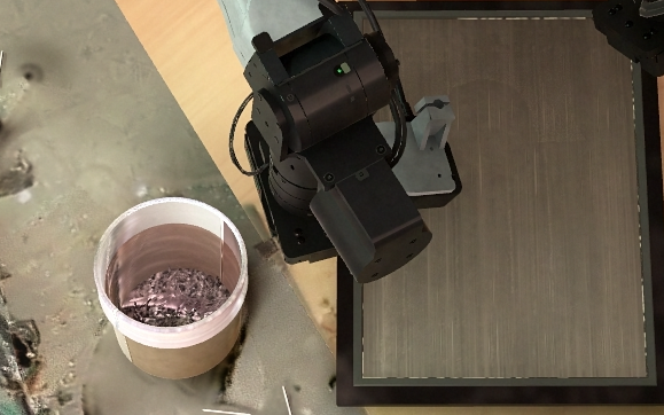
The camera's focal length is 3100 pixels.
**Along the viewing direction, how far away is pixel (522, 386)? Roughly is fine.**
Around 2.1 metres.

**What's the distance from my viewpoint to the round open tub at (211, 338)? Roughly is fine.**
Around 2.1 metres.

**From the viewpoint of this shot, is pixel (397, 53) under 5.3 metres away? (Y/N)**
Y.

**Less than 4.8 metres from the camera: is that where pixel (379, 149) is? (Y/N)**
Y.

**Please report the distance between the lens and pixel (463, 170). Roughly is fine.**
Around 2.2 metres.

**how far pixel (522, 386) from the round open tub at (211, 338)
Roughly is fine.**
Around 0.2 metres.

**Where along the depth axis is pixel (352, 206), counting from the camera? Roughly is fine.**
Around 1.9 metres.

